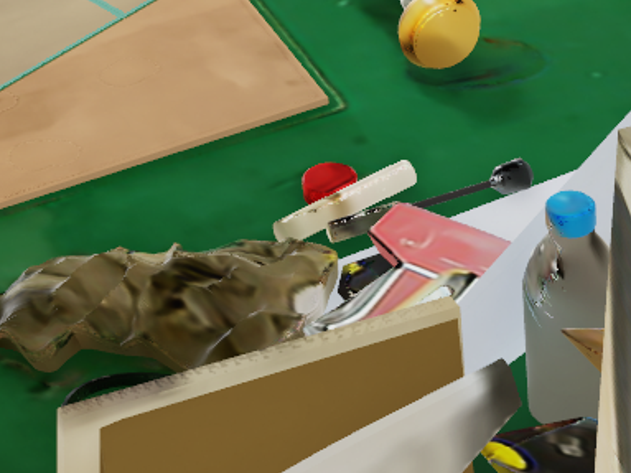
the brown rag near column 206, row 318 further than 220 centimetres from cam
yes
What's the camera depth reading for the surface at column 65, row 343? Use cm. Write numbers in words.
two hundred ninety-five centimetres
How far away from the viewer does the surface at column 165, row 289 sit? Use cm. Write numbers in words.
two hundred ninety-six centimetres
